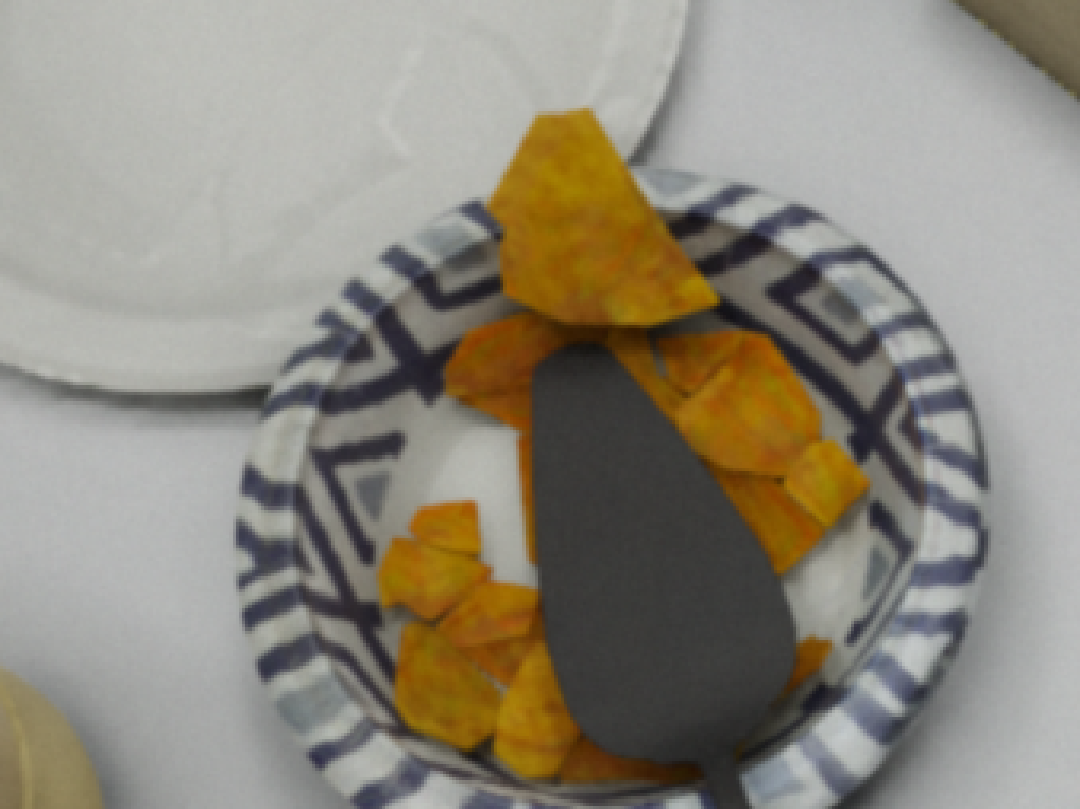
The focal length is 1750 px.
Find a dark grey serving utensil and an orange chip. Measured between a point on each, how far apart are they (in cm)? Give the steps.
Dark grey serving utensil: at (654, 574), depth ≈ 35.0 cm
Orange chip: at (453, 584), depth ≈ 37.1 cm
Offset in the image plane ≈ 4.5 cm
Depth offset = 37.1 - 35.0 = 2.1 cm
Distance = √(offset in the image plane² + depth offset²) = √(4.5² + 2.1²) = 5.0 cm
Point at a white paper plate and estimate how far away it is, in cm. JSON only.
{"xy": [173, 49], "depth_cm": 44.6}
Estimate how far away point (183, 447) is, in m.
0.397
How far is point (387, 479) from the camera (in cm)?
38.1
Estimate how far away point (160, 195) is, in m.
0.426
